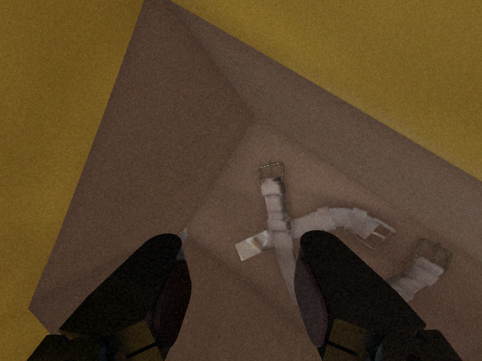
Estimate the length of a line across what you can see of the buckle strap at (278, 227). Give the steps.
True size ≈ 13.3 cm
Edge pixels: (269, 161), (286, 284)
Size in the image = √((286 − 269)² + (284 − 161)²) = 124 px
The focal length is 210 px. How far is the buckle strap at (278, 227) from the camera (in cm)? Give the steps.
Depth = focal length × true size / size in the image = 210 × 13.3 / 124 = 22.5 cm
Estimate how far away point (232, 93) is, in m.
0.148
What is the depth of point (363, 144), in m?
0.082
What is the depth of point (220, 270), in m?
0.247
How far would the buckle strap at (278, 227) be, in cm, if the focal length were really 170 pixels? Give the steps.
Depth = focal length × true size / size in the image = 170 × 13.3 / 124 = 18.2 cm
